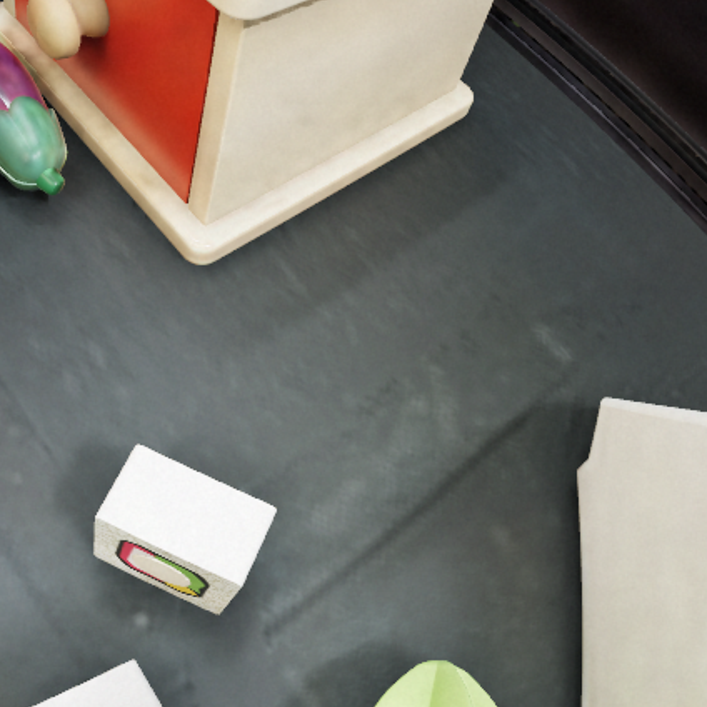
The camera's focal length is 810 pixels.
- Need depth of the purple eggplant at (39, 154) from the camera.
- 9.4 inches
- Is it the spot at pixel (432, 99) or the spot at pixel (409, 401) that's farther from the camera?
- the spot at pixel (432, 99)
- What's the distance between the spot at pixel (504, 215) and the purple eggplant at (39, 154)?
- 6.9 inches
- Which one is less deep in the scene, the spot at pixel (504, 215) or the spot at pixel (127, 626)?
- the spot at pixel (127, 626)
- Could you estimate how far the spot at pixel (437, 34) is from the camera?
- 10.8 inches
